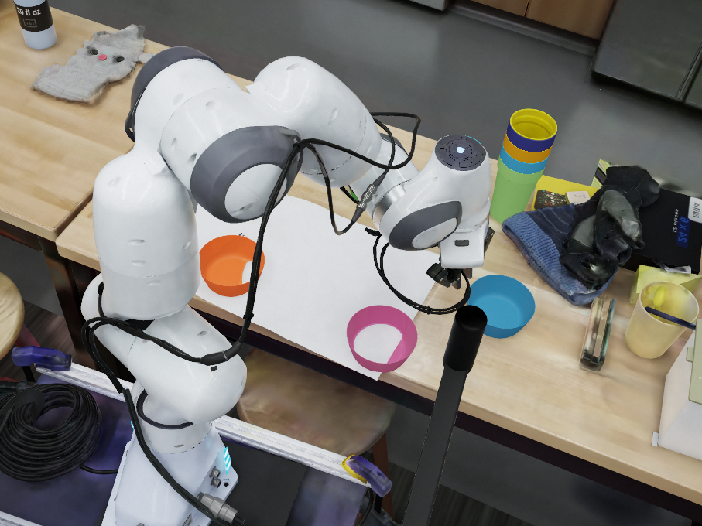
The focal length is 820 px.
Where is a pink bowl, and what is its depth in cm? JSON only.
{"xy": [396, 315], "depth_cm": 141.5}
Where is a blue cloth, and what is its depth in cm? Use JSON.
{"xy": [539, 228], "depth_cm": 158.1}
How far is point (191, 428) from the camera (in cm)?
112.1
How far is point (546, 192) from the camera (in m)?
1.679
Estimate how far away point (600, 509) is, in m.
2.343
